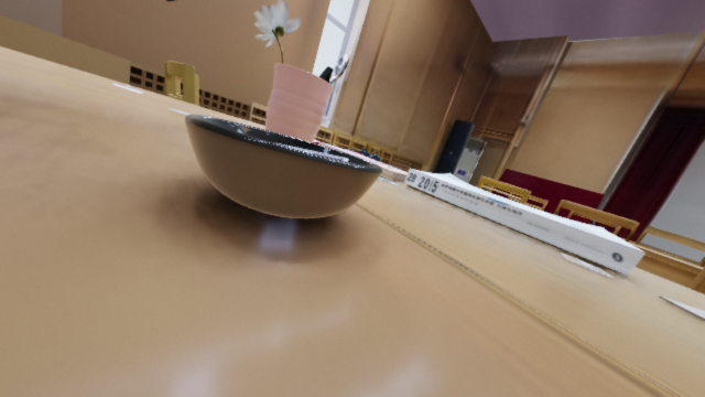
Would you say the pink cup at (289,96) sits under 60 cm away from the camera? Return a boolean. True
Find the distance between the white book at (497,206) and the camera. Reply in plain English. The white book at (497,206) sits about 30.3 cm away.
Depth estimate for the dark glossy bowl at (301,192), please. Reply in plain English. It's 7.8 cm away.
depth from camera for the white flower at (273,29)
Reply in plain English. 28.7 cm.
